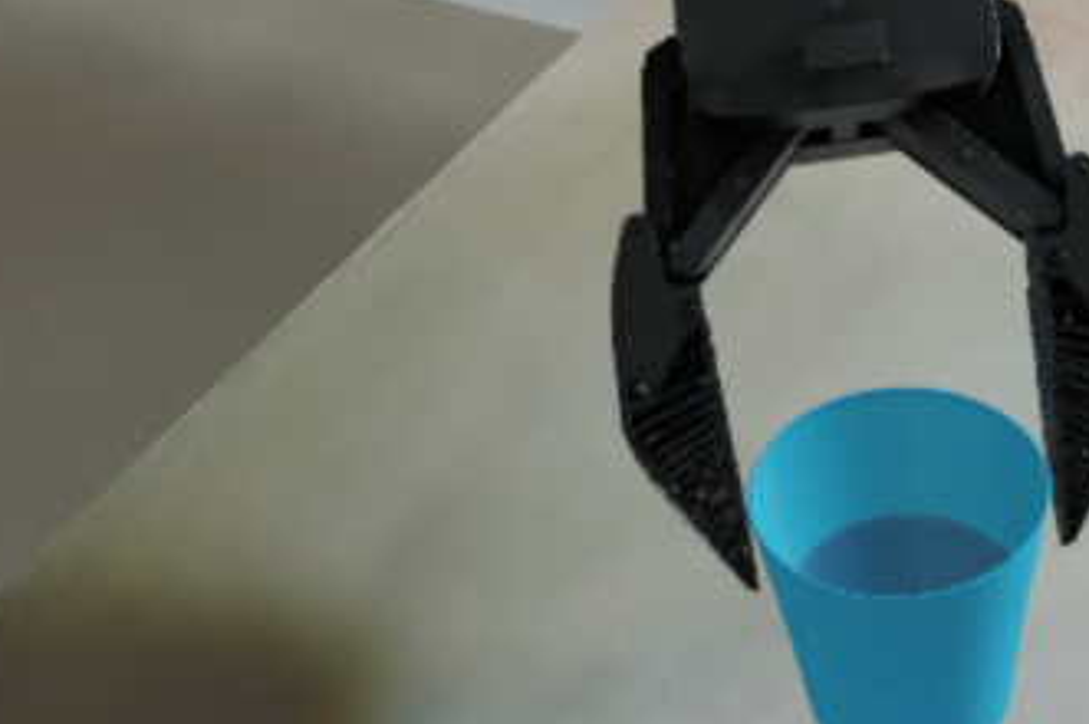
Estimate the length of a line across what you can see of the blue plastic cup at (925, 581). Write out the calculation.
Real span ≈ 7.1 cm
Opposite edges: (760, 548), (1026, 602)
Span in pixels = √((1026 − 760)² + (602 − 548)²) = 271 px
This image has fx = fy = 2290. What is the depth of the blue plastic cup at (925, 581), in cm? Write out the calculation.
Distance from the camera = focal length × real span ÷ span in pixels = 2290 × 7.1 ÷ 271 = 60.0 cm
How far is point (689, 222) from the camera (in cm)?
59.0
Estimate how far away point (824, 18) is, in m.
0.572
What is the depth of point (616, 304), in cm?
57.9
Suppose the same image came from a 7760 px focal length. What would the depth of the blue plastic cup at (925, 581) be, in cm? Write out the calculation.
Distance from the camera = focal length × real span ÷ span in pixels = 7760 × 7.1 ÷ 271 = 203.3 cm
